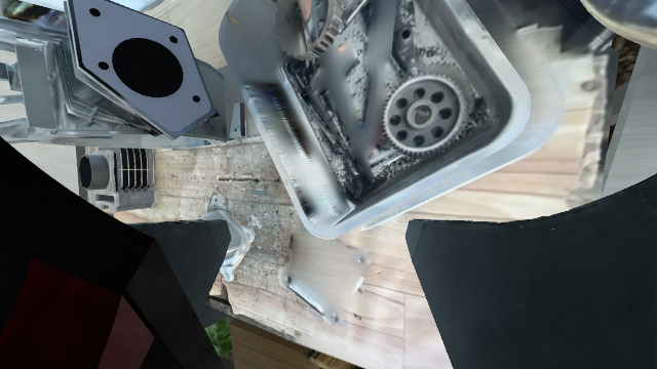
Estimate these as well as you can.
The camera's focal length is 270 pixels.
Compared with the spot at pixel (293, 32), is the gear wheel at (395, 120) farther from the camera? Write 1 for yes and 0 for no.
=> 0
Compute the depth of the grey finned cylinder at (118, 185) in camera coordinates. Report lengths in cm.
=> 45.8
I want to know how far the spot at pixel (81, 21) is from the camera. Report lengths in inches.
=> 8.6
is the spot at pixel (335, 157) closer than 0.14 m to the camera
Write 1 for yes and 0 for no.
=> 0
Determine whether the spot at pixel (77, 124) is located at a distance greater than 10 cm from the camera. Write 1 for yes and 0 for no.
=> 1
